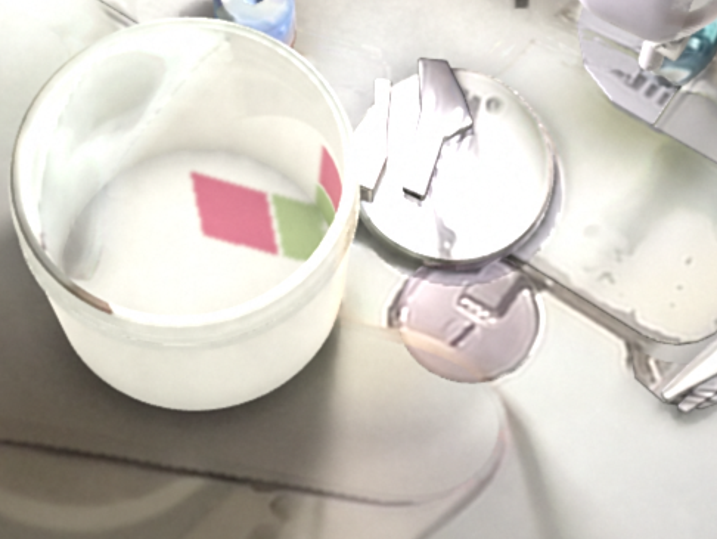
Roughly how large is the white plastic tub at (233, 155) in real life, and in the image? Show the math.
Actual size ≈ 11.2 cm
Edges: (184, 17), (184, 410)
Apparent size = 410 − 17 = 393 px
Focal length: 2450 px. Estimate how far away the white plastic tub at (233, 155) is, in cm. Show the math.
Distance from the camera = focal length × actual size ÷ apparent size = 2450 × 11.2 ÷ 393 = 69.8 cm
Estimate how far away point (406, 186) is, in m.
0.740
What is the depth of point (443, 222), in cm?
73.9
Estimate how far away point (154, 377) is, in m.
0.701
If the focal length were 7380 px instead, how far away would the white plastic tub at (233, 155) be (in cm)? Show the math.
Distance from the camera = focal length × actual size ÷ apparent size = 7380 × 11.2 ÷ 393 = 210.3 cm
